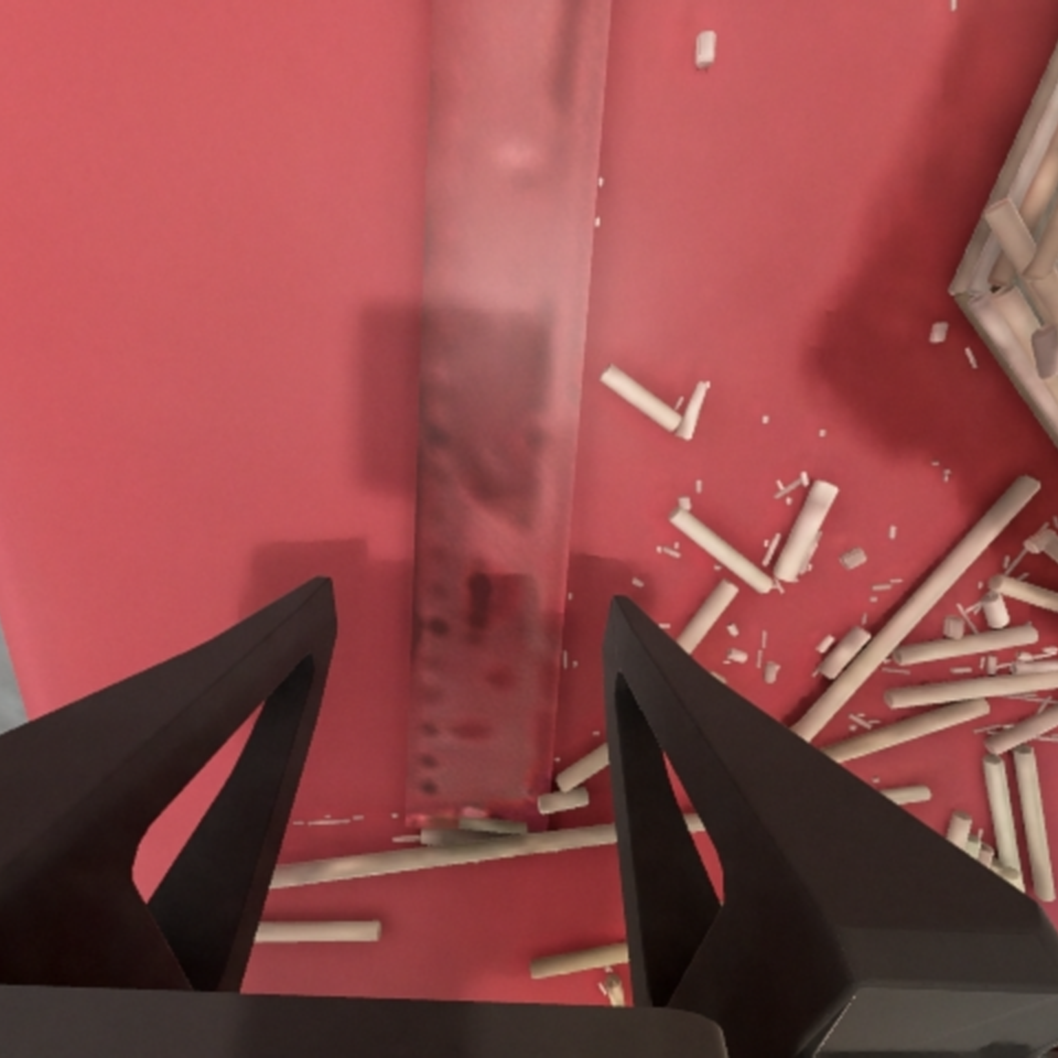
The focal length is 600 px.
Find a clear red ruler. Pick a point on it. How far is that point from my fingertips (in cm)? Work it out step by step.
Where the fingertips would meet: pixel (472, 610), depth ≈ 11.9 cm
Clear red ruler: pixel (499, 170), depth ≈ 13.0 cm
Ahead = object depth - fingertip depth = 13.0 - 11.9 = 1.1 cm
Right of the fingertips ≈ 0.5 cm
Down from the fingertips ≈ -9.3 cm
Straight-line distance = √(ahead² + right² + down²) = √(1.1² + 0.5² + (-9.3)²) = 9.4 cm
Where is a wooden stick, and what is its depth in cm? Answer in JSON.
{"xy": [609, 953], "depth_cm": 18.6}
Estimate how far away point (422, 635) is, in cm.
15.8
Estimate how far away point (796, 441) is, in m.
0.150
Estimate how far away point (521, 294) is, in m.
0.137
